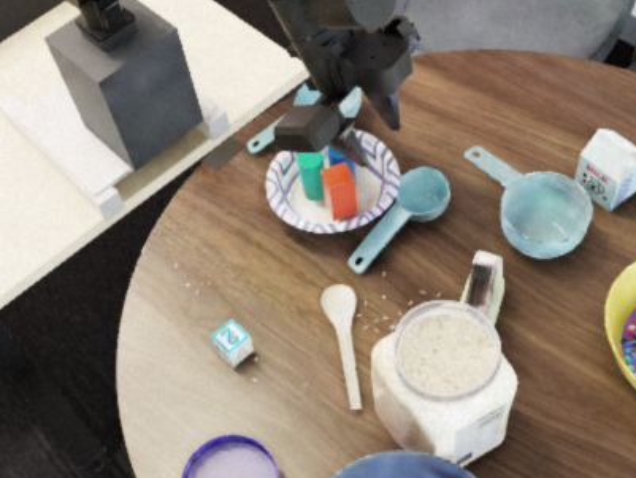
(1) What is the depth value of the light blue measuring cup at pixel (528, 200)?
[A] 2054 mm
[B] 201 mm
[C] 436 mm
[D] 946 mm
Solution: D
(2) Please report the distance between the lens and the large clear jar at pixel (444, 397).
[A] 1113 mm
[B] 690 mm
Solution: B
(3) Now find how far the red-orange block at pixel (343, 189) is from the light blue measuring cup at pixel (528, 200).
[A] 422 mm
[B] 200 mm
[C] 95 mm
Solution: B
